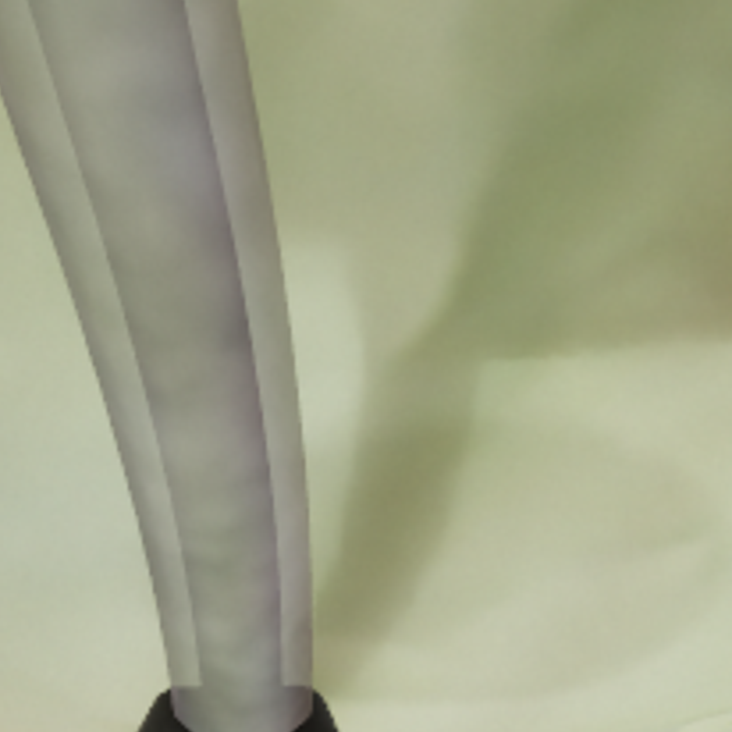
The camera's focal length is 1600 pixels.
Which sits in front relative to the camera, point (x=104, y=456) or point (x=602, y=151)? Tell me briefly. Looking at point (x=104, y=456) and point (x=602, y=151), the camera sits closer to point (x=602, y=151).
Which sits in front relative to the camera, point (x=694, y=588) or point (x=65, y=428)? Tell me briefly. Looking at point (x=694, y=588) and point (x=65, y=428), the camera sits closer to point (x=65, y=428).
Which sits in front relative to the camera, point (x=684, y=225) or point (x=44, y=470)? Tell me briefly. Looking at point (x=684, y=225) and point (x=44, y=470), the camera sits closer to point (x=684, y=225).
